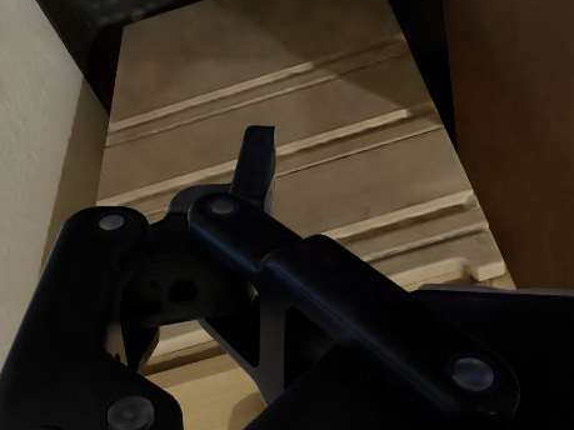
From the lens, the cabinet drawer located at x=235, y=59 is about 84.2 cm away.
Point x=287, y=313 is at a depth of 9.9 cm.
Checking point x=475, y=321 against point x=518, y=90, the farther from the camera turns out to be point x=518, y=90.
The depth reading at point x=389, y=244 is 55.3 cm.
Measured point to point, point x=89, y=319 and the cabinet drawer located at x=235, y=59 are 78.2 cm apart.
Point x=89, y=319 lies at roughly 9.1 cm from the camera.
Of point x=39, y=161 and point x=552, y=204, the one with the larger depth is point x=39, y=161.
